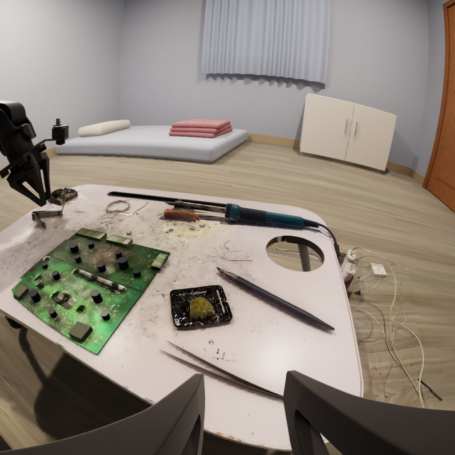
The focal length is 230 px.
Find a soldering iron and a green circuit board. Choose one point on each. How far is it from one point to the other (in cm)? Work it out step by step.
Soldering iron: pixel (244, 214), depth ≈ 36.4 cm
Green circuit board: pixel (77, 270), depth ≈ 24.2 cm
Gap across the image ≈ 22.8 cm
Depth gap = 36.4 - 24.2 = 12.2 cm
Distance = √(gap across the image² + depth gap²) = √(22.8² + 12.2²) = 25.9 cm
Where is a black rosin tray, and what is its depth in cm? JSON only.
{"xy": [194, 308], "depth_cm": 20.6}
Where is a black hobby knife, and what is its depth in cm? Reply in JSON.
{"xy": [261, 292], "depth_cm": 23.2}
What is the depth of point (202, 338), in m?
0.19
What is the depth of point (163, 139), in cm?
167.9
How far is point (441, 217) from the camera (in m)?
1.12
